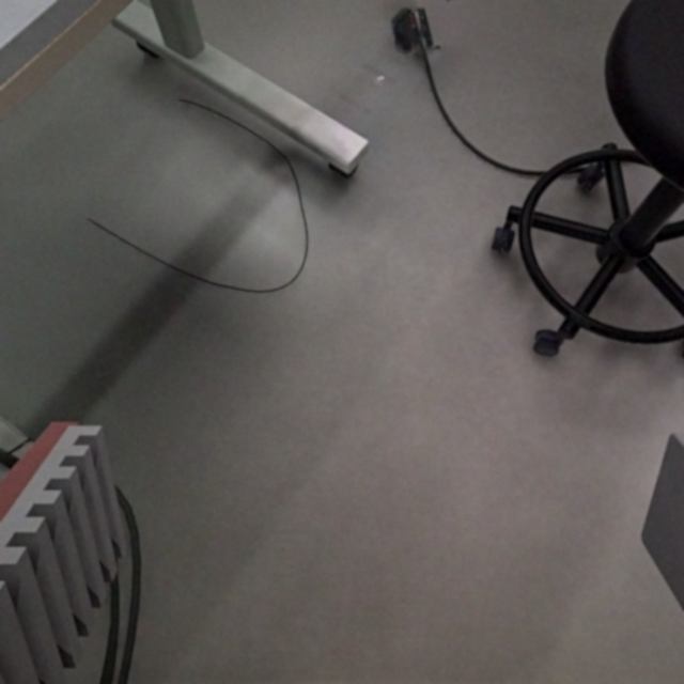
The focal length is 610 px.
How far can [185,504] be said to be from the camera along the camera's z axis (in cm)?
88.6

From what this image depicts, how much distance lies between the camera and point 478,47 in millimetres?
1184

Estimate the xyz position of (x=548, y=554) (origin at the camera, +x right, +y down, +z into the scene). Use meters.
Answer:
(0.292, 0.299, 0.860)

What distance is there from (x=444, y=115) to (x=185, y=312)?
0.588 m

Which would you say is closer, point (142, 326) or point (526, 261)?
point (526, 261)

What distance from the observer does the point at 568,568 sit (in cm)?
85.3

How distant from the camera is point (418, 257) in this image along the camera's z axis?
3.363 feet

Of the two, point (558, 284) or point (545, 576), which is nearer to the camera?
point (545, 576)

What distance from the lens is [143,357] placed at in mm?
966

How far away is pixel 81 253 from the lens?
103.1 cm

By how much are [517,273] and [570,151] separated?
0.271m

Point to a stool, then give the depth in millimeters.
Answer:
(636, 105), 586 millimeters

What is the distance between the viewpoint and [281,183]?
1.078 meters

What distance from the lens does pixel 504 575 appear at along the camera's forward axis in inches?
33.47

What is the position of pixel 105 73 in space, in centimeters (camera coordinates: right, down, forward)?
(-45.4, -51.5, 116.7)

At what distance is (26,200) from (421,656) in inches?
38.36

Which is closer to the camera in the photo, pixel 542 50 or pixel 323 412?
pixel 323 412

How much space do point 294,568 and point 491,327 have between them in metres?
0.475
